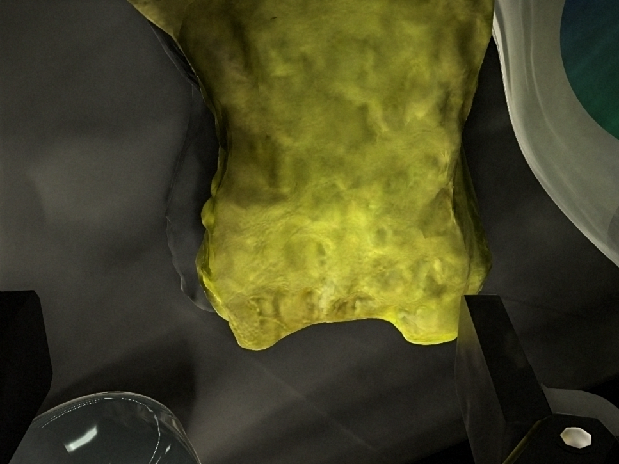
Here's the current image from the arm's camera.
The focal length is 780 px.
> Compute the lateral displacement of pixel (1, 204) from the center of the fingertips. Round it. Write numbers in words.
Five centimetres left
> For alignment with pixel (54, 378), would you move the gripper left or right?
Left
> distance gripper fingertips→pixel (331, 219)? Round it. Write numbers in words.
Two centimetres
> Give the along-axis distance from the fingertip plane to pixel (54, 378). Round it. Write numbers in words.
Two centimetres
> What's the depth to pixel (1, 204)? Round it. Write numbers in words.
Sixteen centimetres
